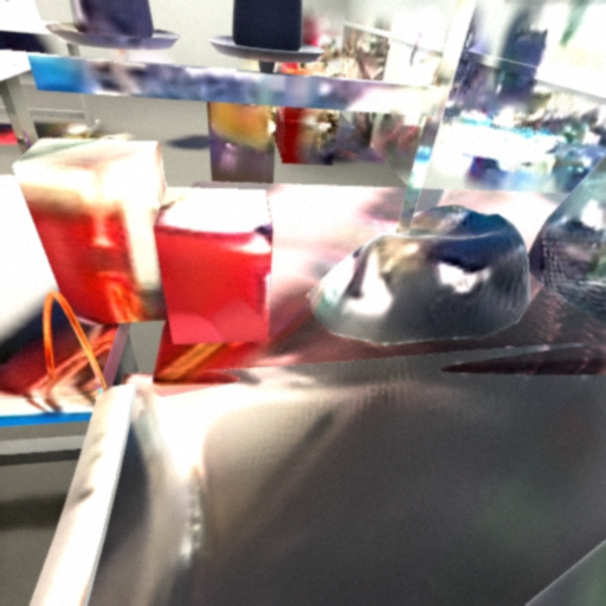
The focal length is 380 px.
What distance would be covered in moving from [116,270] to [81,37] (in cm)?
19.5

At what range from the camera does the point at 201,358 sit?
39.8 cm

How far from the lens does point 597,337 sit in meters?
0.485

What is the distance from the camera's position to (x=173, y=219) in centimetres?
33.2

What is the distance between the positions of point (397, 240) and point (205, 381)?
25.3cm

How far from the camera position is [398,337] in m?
0.434

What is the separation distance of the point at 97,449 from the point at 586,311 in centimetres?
61.0

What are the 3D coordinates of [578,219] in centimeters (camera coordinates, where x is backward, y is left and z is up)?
(-52.8, -38.2, 11.6)

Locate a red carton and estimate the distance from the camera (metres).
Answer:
(208, 297), 0.374 metres

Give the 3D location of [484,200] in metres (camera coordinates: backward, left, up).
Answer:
(-0.824, -0.394, 0.222)

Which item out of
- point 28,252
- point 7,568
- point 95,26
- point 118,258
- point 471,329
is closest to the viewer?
point 95,26

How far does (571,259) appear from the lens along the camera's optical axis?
52.9 centimetres

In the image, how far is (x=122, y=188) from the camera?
0.336m

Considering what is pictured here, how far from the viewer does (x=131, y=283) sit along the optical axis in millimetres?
397

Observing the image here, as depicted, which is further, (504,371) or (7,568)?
(7,568)

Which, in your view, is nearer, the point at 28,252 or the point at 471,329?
the point at 471,329

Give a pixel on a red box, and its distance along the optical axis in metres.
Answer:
(82,218), 0.345 metres

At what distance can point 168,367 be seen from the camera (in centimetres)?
38.4

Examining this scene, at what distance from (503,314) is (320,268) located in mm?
245
